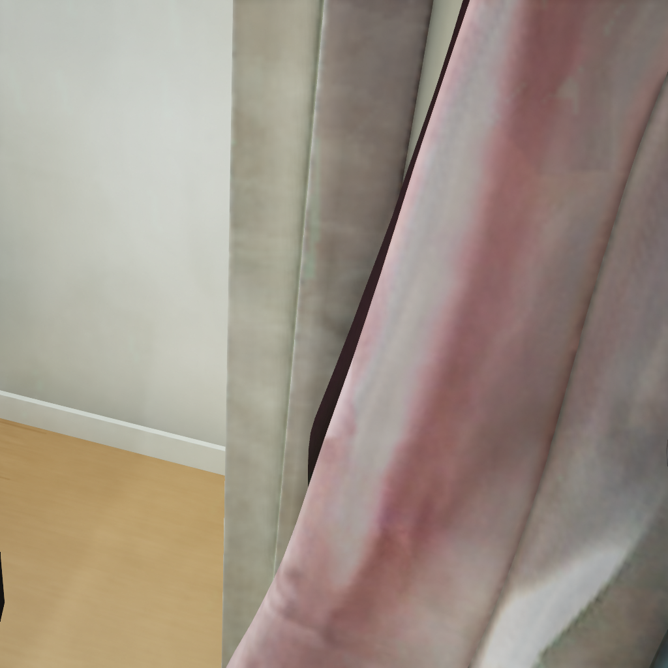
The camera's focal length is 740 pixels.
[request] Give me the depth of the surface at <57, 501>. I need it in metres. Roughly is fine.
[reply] approximately 1.5 m
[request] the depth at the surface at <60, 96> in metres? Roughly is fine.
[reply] approximately 1.1 m
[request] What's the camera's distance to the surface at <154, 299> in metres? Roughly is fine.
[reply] approximately 1.3 m
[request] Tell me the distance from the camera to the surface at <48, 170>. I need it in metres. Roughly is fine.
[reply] approximately 1.2 m
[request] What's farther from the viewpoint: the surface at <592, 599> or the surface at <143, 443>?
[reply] the surface at <143, 443>
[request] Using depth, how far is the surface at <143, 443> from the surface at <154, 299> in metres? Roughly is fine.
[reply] approximately 0.4 m
